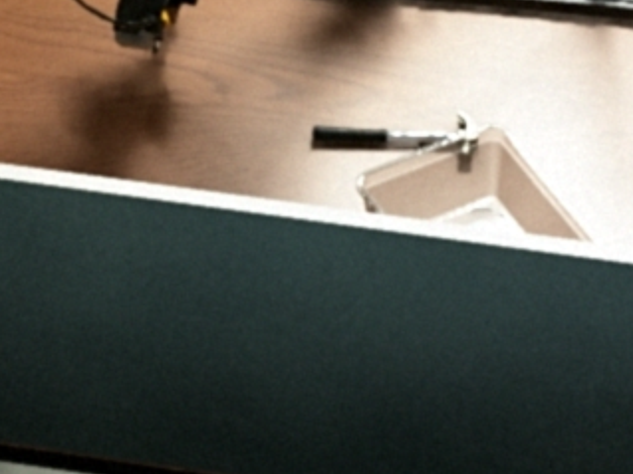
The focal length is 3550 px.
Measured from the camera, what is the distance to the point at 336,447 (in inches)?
139.66

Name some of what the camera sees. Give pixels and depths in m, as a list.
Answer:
- hammer (366, 137): 3.943 m

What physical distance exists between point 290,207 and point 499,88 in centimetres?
72.8

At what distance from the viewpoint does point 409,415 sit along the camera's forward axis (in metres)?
3.491

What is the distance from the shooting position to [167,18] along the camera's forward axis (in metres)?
4.033

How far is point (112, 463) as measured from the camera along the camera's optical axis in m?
3.635

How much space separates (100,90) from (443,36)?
1.311 ft

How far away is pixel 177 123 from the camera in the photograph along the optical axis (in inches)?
156.81

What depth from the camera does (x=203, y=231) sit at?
3367 mm

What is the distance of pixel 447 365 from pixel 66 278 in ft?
1.245

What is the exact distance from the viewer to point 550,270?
3307 mm

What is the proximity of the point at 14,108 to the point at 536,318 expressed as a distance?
0.880 m

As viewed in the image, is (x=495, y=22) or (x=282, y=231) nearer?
(x=282, y=231)

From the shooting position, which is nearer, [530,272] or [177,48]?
[530,272]

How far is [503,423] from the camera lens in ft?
11.385

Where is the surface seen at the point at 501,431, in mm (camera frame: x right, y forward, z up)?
(181, 3479, -190)

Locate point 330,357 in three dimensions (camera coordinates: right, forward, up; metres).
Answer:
(0.014, 3.456, -0.118)
